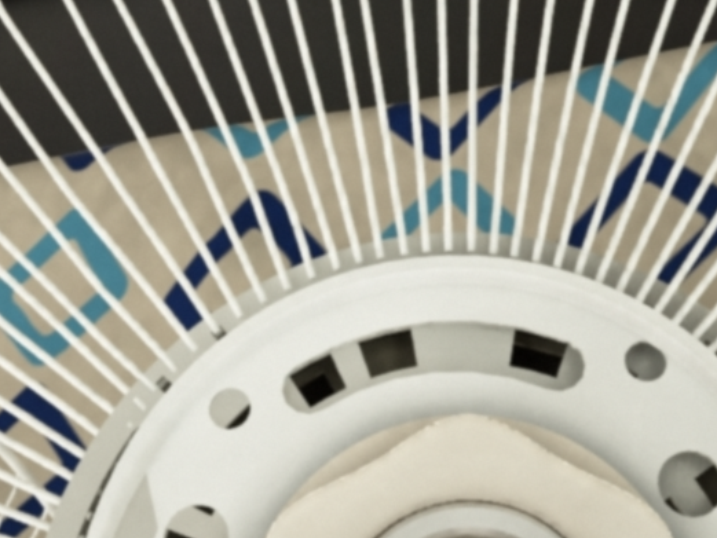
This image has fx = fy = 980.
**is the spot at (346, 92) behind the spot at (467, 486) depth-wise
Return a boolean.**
True

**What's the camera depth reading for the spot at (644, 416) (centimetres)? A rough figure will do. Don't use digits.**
Thirteen centimetres

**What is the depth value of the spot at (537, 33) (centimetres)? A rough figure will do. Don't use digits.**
Forty-seven centimetres

